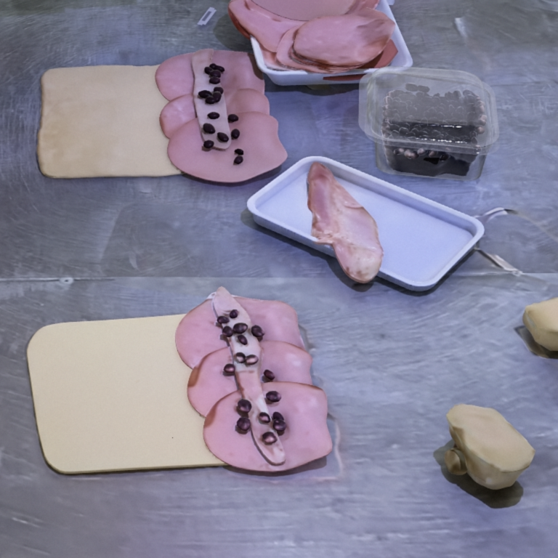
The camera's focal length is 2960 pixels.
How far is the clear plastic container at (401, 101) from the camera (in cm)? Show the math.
Actual size ≈ 14.5 cm
Edges: (358, 118), (499, 127)
Size in pixels = √((499 − 358)² + (127 − 118)²) = 141 px
Distance = focal length × actual size ÷ size in pixels = 2960 × 14.5 ÷ 141 = 304.4 cm
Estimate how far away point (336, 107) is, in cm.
313.4
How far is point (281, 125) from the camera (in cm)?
310.2
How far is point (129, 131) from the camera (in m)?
3.075
